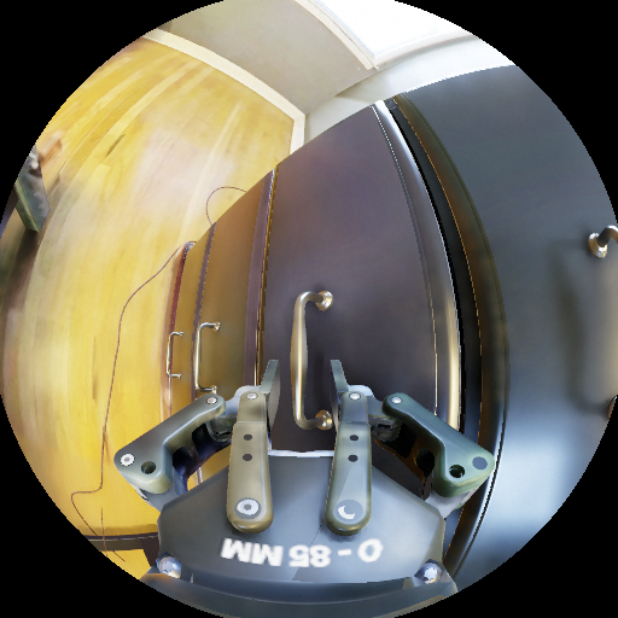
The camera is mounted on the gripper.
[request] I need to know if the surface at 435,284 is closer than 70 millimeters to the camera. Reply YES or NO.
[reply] NO
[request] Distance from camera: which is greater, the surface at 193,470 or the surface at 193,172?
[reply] the surface at 193,172
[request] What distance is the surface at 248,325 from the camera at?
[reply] 256 millimeters
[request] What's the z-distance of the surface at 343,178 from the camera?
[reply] 191 millimeters
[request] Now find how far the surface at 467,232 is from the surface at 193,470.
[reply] 201 millimeters
